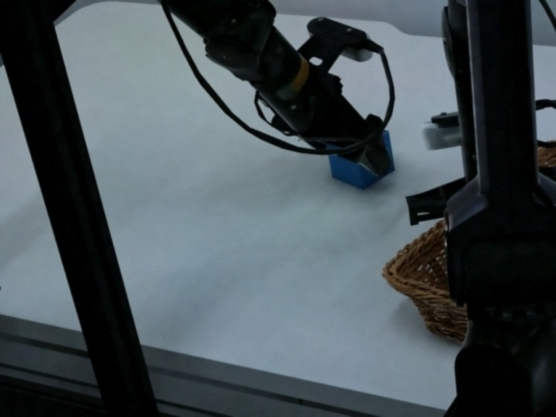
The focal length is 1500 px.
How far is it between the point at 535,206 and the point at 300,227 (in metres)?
0.546

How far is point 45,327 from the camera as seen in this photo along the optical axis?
59.00 inches

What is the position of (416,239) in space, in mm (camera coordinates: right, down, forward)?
(128, 29, 1392)

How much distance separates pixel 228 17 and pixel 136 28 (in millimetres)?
691

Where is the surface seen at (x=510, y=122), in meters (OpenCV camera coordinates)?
(0.157, -0.058, 1.013)

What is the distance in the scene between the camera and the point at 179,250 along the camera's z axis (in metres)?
1.571

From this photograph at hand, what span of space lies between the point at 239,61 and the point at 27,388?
37.0 centimetres

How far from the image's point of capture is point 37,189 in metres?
1.737

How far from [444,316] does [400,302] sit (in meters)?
0.099

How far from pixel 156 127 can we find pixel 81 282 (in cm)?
67.4

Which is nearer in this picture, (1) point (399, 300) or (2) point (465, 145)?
(2) point (465, 145)

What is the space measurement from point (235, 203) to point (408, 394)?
40.2 centimetres

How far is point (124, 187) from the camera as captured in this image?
1705 millimetres

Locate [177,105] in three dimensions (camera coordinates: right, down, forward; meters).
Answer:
(-0.125, -0.128, 1.861)

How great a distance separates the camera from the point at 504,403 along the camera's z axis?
3.585ft

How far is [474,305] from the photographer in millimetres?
1089

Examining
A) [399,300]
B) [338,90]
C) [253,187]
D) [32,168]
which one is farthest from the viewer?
[32,168]

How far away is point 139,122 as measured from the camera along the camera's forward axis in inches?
72.37

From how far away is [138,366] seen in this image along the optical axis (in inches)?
47.70

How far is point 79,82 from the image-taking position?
6.450 ft

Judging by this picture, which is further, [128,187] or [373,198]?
[128,187]

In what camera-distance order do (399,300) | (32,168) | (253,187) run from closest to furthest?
(399,300)
(253,187)
(32,168)

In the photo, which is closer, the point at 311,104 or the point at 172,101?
the point at 311,104
